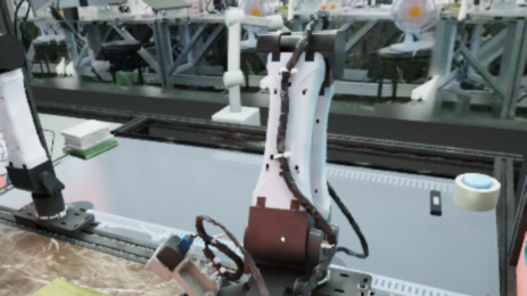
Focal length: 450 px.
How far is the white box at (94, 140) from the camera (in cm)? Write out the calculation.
Real span ≈ 14.0 cm
Endpoints: (66, 146), (112, 137)
Apparent span = √((112 − 66)² + (146 − 137)²) = 47 px
Distance from the camera = focal length × real span / apparent span = 450 × 14.0 / 47 = 134.0 cm
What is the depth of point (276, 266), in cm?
52.2
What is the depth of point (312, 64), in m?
0.505
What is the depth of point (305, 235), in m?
0.483
